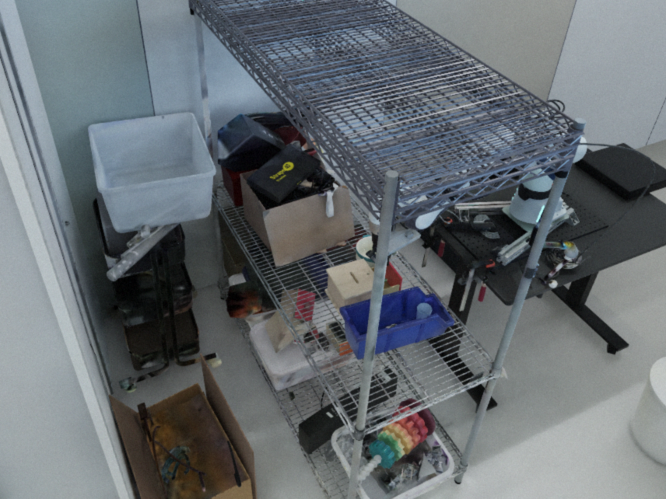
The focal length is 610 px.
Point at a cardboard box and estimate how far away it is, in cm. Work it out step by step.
Position in the image: (309, 221)
Endpoints: (247, 221), (351, 206)
Apparent size = √((351 - 247)² + (221 - 206)²) = 105 px
Real size ≈ 42.3 cm
Distance = focal length · real size / apparent size = 610 · 42.3 / 105 = 245.7 cm
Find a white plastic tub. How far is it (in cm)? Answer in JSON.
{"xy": [169, 167], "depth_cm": 259.8}
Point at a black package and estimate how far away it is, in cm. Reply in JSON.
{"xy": [301, 165], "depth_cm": 237.3}
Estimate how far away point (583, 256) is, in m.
2.334
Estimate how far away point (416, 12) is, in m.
2.796
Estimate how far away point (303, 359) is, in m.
2.492
